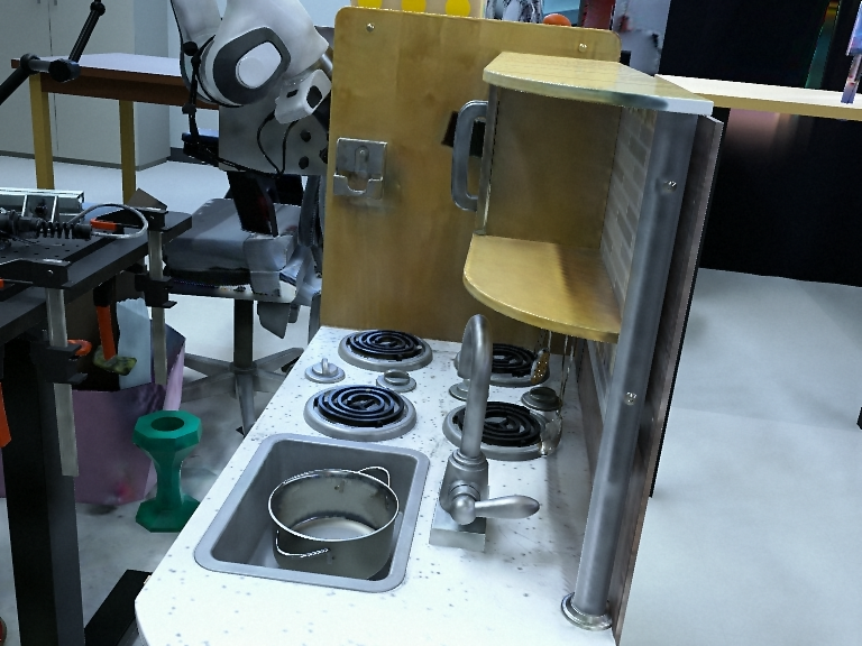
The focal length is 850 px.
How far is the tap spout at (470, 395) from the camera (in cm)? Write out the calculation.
Real span ≈ 13.1 cm
Opposite edges: (463, 455), (481, 315)
Span in the image = √((481 − 463)² + (455 − 315)²) = 141 px
Distance from the camera = focal length × real span ÷ span in the image = 850 × 13.1 ÷ 141 = 79.0 cm
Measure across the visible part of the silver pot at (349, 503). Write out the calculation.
Real span ≈ 11.8 cm
Opposite edges: (271, 528), (395, 521)
Span in the image = √((395 − 271)² + (528 − 521)²) = 124 px
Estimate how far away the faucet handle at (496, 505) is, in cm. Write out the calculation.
Real span ≈ 8.1 cm
Opposite edges: (448, 505), (539, 505)
Span in the image = 539 − 448 = 91 px
Distance from the camera = focal length × real span ÷ span in the image = 850 × 8.1 ÷ 91 = 75.7 cm
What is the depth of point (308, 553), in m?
0.77
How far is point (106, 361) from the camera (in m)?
1.65
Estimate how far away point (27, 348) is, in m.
1.02
